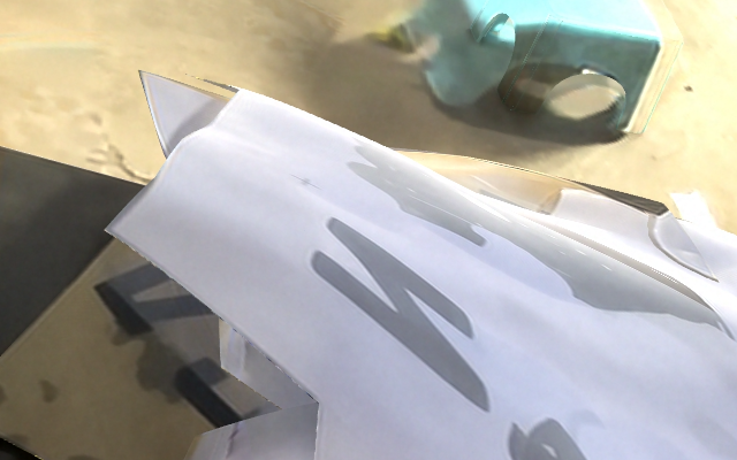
How much distance separates the camera from pixel (722,298)?
(1) 67.1 in
(2) 42.4 in
(3) 26.8 in
(4) 106.1 in
=> 3
How much distance separates the camera from pixel (316,151)?
(1) 12.9 in
(2) 22.1 in
=> 2
How much distance separates the camera from pixel (586,447)?
(1) 37.5 in
(2) 5.3 in
(3) 19.5 in
(4) 10.1 in
=> 3
How much distance separates the camera from pixel (590,301)?
(1) 22.7 in
(2) 47.8 in
(3) 100.8 in
=> 1
How much distance separates the camera from pixel (111,227)?
(1) 17.1 in
(2) 37.5 in
=> 1
